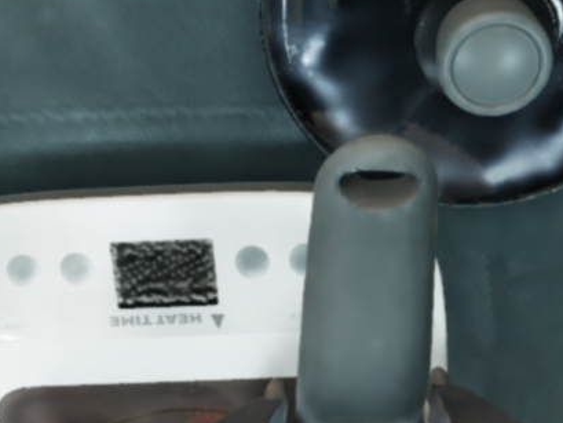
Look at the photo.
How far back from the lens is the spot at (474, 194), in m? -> It's roughly 0.23 metres from the lens.
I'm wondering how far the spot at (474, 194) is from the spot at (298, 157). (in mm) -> Just about 50 millimetres.
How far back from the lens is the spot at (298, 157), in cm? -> Looks like 24 centimetres.
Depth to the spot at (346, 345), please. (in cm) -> The camera is 14 centimetres from the spot at (346, 345).
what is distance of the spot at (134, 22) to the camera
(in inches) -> It's roughly 9 inches from the lens.
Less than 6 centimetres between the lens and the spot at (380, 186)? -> No
